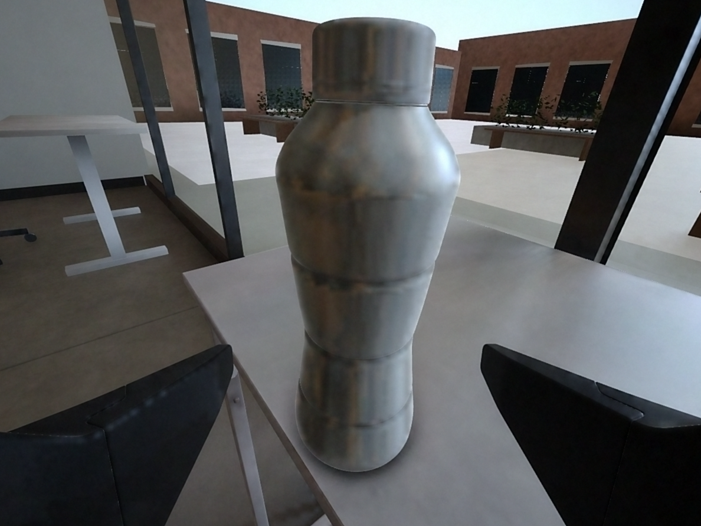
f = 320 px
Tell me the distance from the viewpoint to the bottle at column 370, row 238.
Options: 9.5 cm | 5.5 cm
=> 9.5 cm
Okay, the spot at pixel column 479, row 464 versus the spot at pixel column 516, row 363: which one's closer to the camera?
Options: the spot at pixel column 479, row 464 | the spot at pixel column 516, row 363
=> the spot at pixel column 516, row 363
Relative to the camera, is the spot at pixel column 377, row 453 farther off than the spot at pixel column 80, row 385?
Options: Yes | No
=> No
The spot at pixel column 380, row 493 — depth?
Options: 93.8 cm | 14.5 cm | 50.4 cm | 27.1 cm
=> 14.5 cm
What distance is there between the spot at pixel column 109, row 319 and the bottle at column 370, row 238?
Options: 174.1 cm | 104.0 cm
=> 174.1 cm
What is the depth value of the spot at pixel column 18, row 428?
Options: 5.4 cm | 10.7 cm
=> 5.4 cm
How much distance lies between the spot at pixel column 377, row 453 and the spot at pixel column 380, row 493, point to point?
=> 2.0 cm
